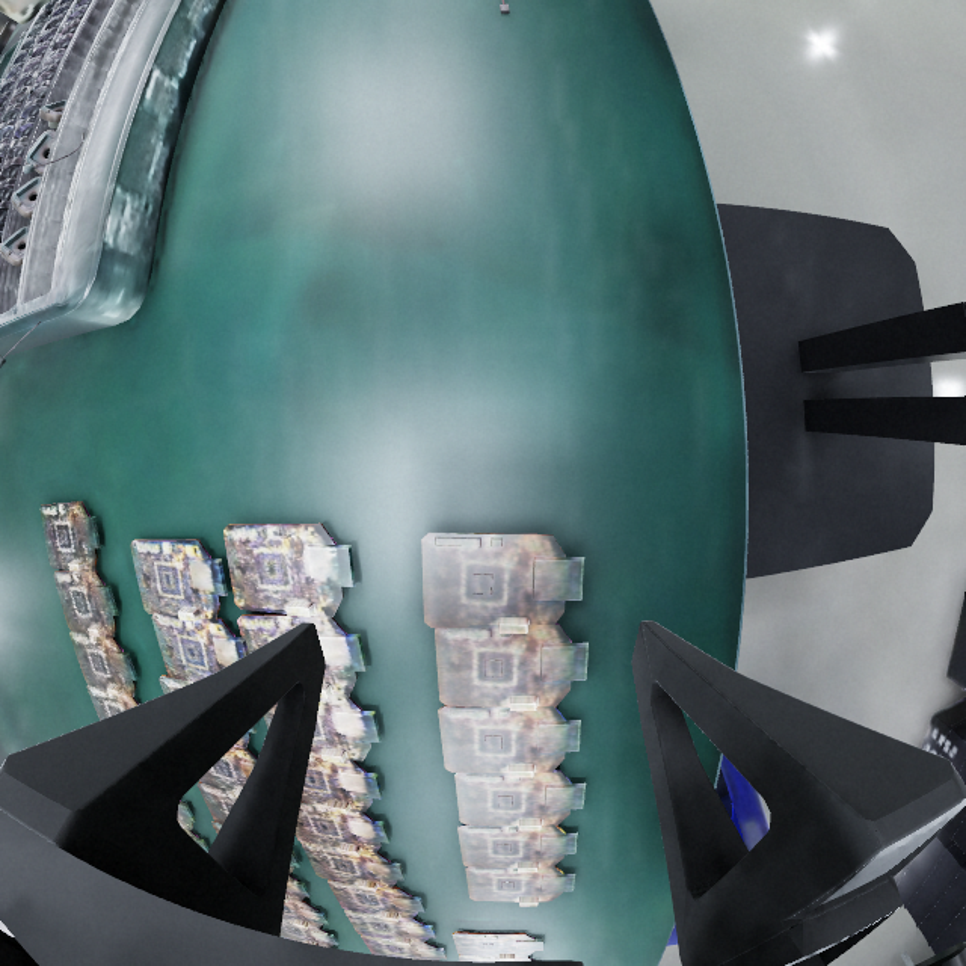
1. Tell me how much farther the gripper must advance to line up with the circuit board at (455, 575). Give it in inches.
The circuit board at (455, 575) is 2.7 in ahead.
2. Check the wrist cam and decide if the hand goes up or down to aim at the spot at pixel (49, 607).
It's down.
3. For the next grasp on the spot at pixel (49, 607), shift left or shift right?
Should be left.
